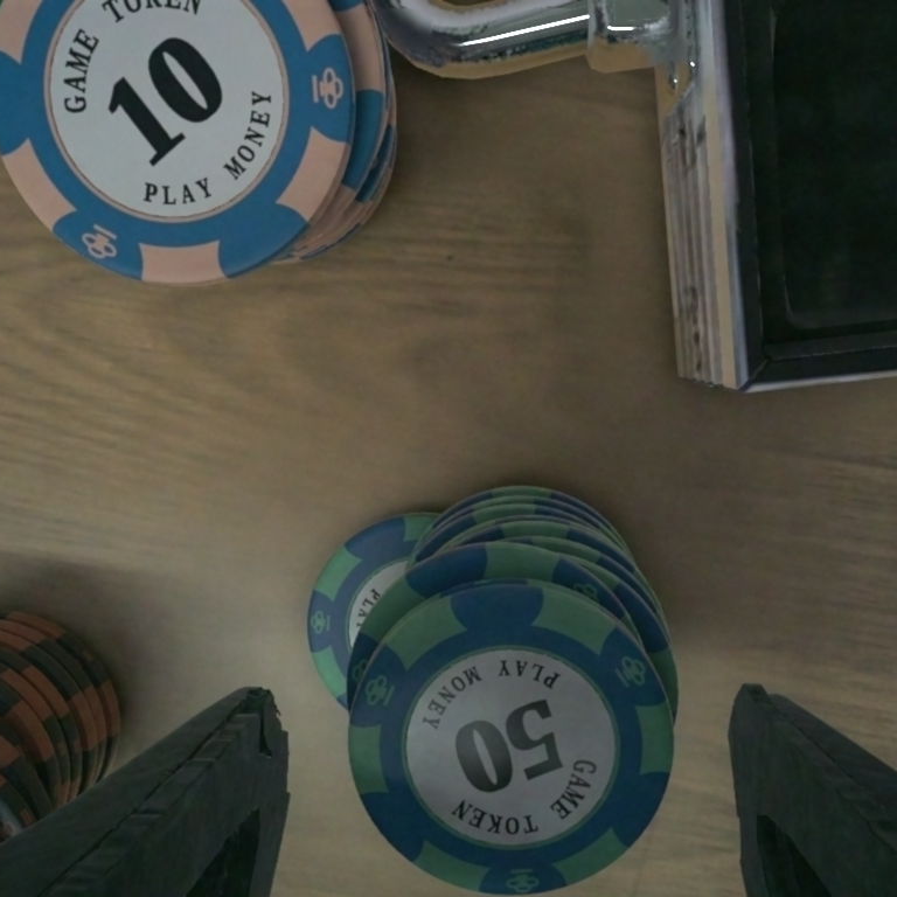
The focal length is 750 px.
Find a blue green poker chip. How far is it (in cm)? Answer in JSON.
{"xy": [503, 738], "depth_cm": 9.0}
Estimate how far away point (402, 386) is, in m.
0.12
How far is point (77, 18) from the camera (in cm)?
7.9
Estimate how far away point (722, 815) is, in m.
0.13
